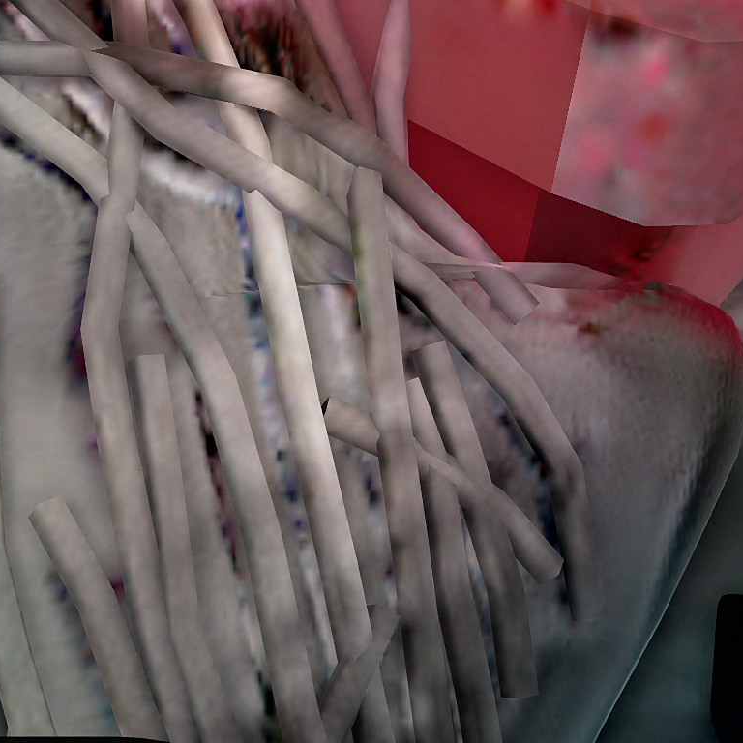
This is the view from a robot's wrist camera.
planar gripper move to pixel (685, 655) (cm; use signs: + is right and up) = +4.3, -0.3
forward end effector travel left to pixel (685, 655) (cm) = 0.6
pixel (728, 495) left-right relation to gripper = right
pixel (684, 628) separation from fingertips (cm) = 4.5
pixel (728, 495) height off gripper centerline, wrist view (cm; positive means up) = +1.1
